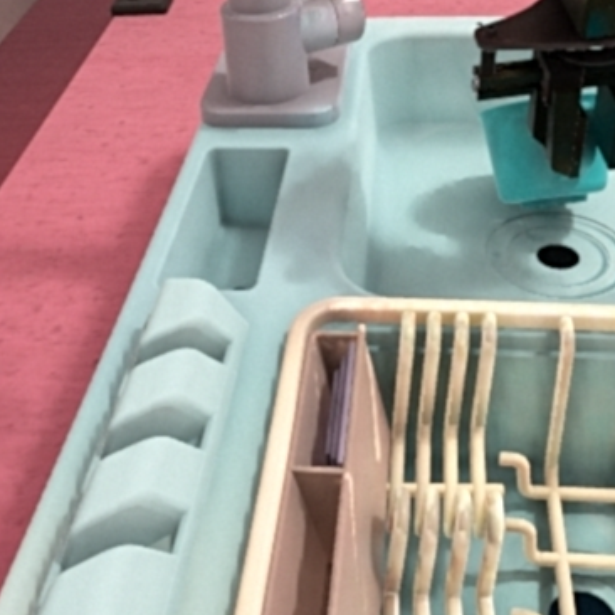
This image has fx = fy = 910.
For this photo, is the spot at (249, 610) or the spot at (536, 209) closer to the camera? The spot at (249, 610).
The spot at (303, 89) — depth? 40.7 cm.
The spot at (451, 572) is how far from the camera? 25.0 cm.
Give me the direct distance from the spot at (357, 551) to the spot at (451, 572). 3.1 cm.
